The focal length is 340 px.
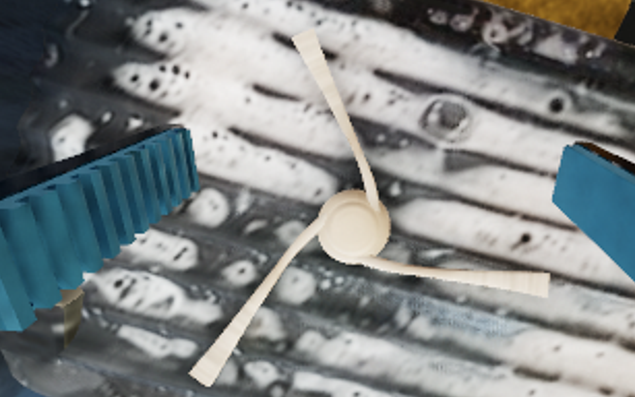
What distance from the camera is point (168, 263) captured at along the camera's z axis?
15.7cm

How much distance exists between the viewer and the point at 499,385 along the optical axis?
5.50 inches

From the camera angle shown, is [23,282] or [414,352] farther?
[414,352]

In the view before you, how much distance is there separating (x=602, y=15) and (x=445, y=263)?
0.180 m

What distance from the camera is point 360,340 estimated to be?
0.148m

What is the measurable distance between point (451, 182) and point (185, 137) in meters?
0.101

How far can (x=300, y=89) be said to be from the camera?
0.474 ft

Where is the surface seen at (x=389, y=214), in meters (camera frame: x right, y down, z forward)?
(0.032, 0.006, 0.142)

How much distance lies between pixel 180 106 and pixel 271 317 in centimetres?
9.6

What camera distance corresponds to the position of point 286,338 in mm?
152

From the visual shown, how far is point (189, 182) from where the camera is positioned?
0.091 metres

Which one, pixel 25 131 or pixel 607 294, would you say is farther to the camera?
pixel 25 131

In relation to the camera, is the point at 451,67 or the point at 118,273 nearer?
the point at 451,67

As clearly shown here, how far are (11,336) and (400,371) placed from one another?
0.509ft

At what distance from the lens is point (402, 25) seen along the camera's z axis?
13.4 cm

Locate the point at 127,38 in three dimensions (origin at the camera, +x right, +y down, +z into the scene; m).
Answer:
(-0.076, -0.068, 0.154)

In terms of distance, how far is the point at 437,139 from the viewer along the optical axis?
5.33 inches
